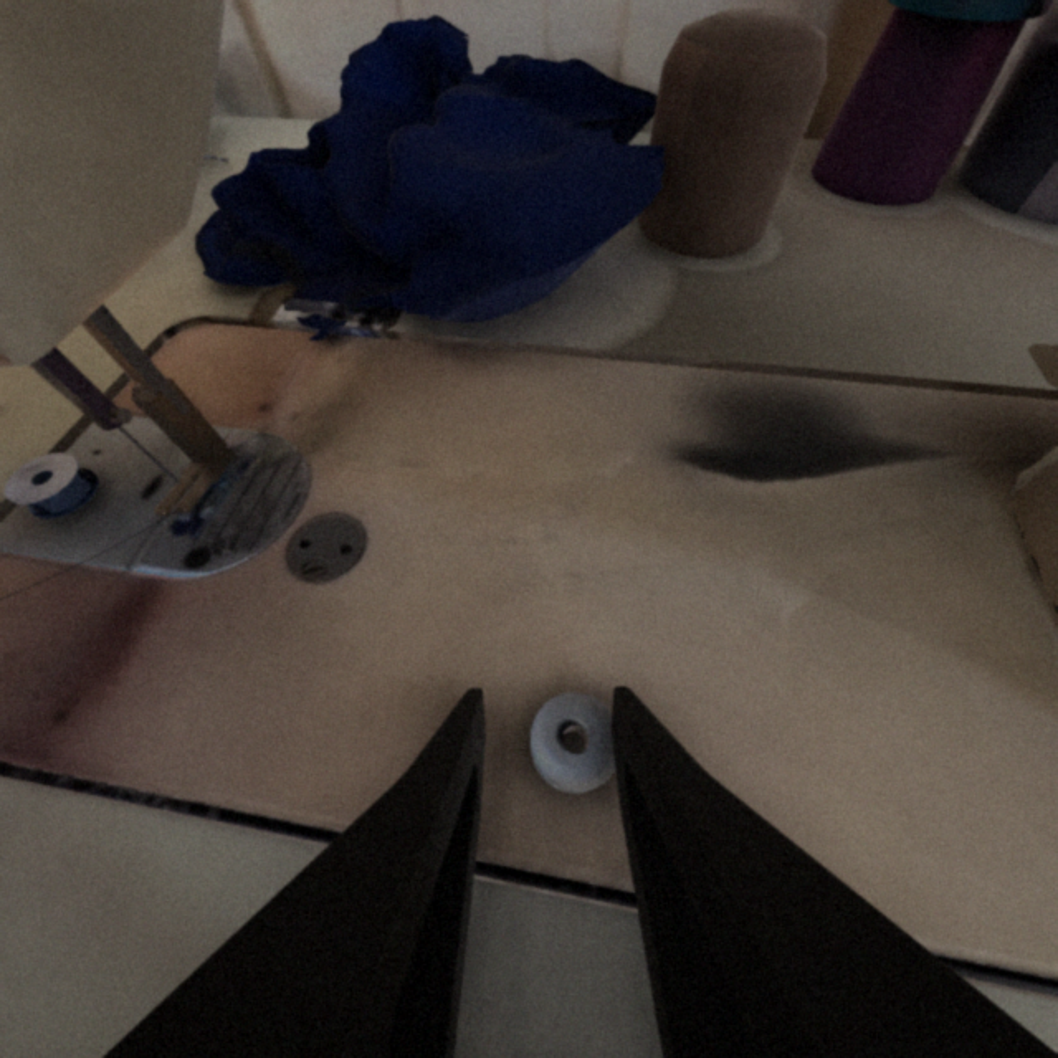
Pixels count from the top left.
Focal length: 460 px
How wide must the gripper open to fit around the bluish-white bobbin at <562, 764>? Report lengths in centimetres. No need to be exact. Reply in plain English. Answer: I'd estimate 2 centimeters.
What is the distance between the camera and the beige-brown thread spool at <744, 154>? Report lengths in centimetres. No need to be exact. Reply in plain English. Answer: Somewhere near 19 centimeters.
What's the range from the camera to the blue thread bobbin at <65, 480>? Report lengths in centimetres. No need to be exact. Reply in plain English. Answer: It's roughly 15 centimeters from the lens.
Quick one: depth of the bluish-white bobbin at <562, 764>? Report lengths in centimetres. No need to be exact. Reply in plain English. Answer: Maybe 10 centimeters.
